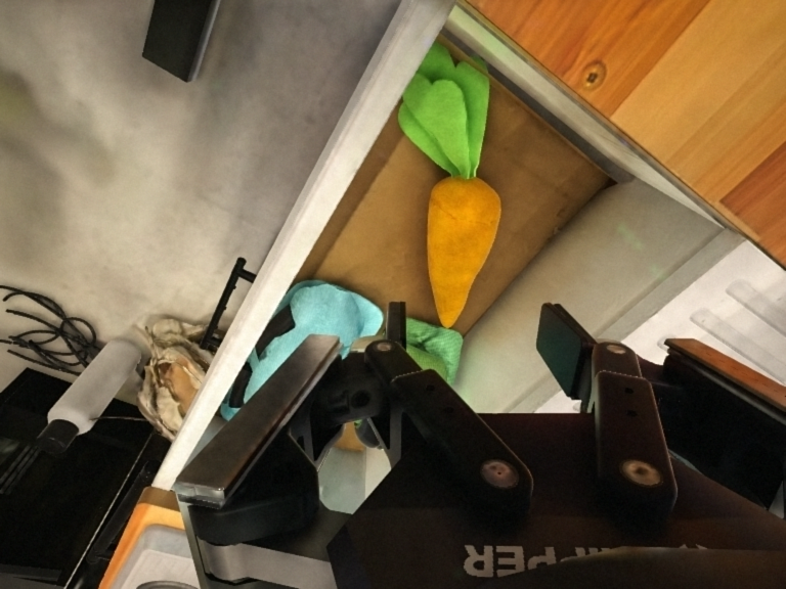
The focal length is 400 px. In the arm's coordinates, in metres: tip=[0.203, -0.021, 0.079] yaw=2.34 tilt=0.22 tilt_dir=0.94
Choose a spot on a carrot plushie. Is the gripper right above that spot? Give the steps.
Carrot plushie: at (434, 100)
Where the gripper would land: (449, 249)
Error right in the image ≈ -0.010 m
Error up in the image ≈ 0.073 m
Image right, in the arm's axes = (cos(yaw), sin(yaw)) = (cos(2.34), sin(2.34)) = (-0.696, 0.718)
Image up, in the arm's axes = (-sin(yaw), cos(yaw)) = (-0.718, -0.696)
Move = error right × image right + error up × image up = -0.010 × (-0.696, 0.718) + 0.073 × (-0.718, -0.696) = (-0.045, -0.058) m
Goal = tip + move = (0.203, -0.021) + (-0.045, -0.058) = (0.158, -0.079) m
Distance to move = √((-0.045)² + (-0.058)²) = 0.073 m
Lined up (within 0.02 m)? 0.073 ≥ 0.02, so no
